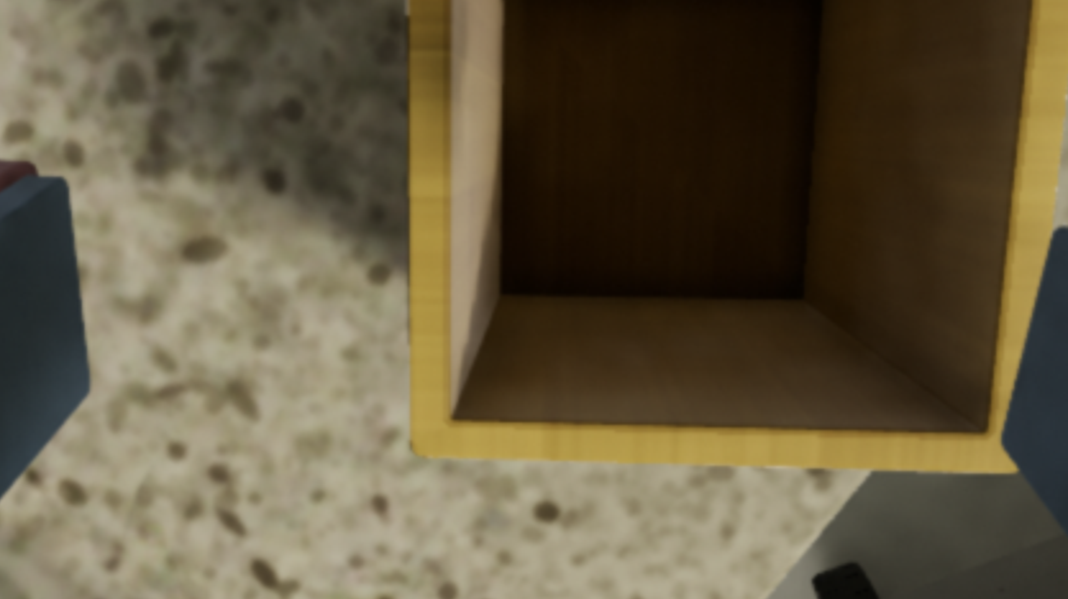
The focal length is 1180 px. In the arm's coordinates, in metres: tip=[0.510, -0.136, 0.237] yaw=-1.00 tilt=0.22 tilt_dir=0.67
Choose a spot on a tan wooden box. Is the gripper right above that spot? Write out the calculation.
Tan wooden box: pixel (692, 157)
Spot straight below the gripper: (556, 179)
Error right in the picture ≈ 0.033 m
Error up in the picture ≈ 0.006 m
Picture right, in the arm's axes = (cos(yaw), sin(yaw)) = (cos(-1.00), sin(-1.00)) = (0.540, -0.841)
Picture up, in the arm's axes = (-sin(yaw), cos(yaw)) = (0.841, 0.540)
Move = error right × picture right + error up × picture up = 0.033 × (0.540, -0.841) + 0.006 × (0.841, 0.540) = (0.023, -0.025) m
Target = tip + move = (0.510, -0.136) + (0.023, -0.025) = (0.533, -0.161) m
Length of the move = √(0.023² + (-0.025)²) = 0.034 m
Lined up (within 0.02 m)? 0.034 ≥ 0.02, so no
